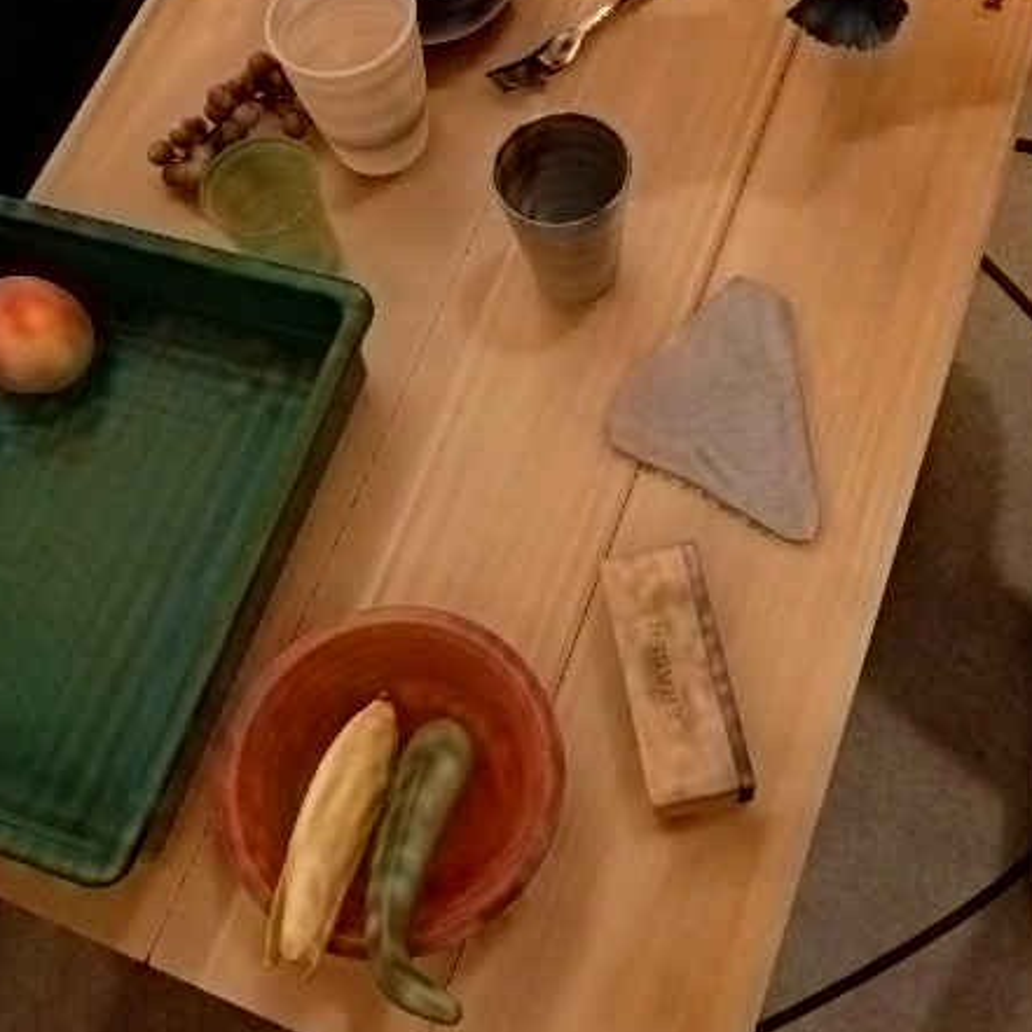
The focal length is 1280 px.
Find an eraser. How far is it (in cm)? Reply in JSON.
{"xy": [689, 719], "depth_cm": 62.0}
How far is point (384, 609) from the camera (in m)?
0.637
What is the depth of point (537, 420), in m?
0.738
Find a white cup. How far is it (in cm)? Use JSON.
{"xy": [375, 101], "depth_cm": 74.1}
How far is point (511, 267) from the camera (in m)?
0.781
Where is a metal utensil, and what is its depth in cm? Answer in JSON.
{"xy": [558, 52], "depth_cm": 83.8}
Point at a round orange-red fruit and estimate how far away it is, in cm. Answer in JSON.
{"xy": [47, 352], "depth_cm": 72.6}
